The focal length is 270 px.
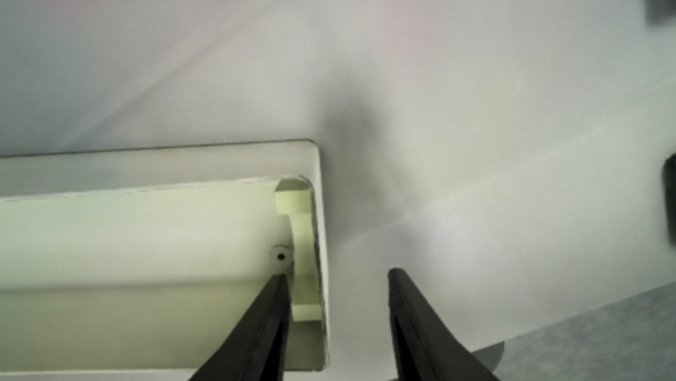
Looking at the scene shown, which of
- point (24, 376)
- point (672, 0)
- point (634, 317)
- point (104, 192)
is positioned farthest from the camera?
point (634, 317)

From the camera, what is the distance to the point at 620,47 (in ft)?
0.414

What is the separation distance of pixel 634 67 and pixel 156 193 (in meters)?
0.248

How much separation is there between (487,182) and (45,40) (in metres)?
0.232

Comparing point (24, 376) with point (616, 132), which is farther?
point (24, 376)

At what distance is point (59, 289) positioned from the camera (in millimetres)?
161

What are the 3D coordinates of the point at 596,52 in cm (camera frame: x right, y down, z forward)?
(12.0, -6.4, 12.7)

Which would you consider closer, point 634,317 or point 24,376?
point 24,376

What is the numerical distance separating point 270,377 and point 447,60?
0.146m

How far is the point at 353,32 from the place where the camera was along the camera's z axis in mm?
122

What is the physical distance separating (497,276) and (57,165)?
9.55 inches

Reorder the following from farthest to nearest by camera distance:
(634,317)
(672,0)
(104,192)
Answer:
(634,317), (672,0), (104,192)

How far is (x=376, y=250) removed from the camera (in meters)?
0.167

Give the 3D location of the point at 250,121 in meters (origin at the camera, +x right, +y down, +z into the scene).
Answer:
(-0.046, -0.035, 0.137)

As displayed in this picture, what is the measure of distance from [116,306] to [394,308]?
154mm

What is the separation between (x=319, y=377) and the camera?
21.3cm

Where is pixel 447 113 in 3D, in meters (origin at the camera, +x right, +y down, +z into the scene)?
(0.055, -0.039, 0.136)

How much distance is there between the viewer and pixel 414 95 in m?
0.133

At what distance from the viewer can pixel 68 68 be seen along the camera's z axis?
12.7cm

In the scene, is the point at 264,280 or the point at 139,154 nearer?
the point at 139,154

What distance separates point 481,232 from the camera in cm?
16.3

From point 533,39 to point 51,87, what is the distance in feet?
0.765

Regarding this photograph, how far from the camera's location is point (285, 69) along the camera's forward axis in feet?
0.420
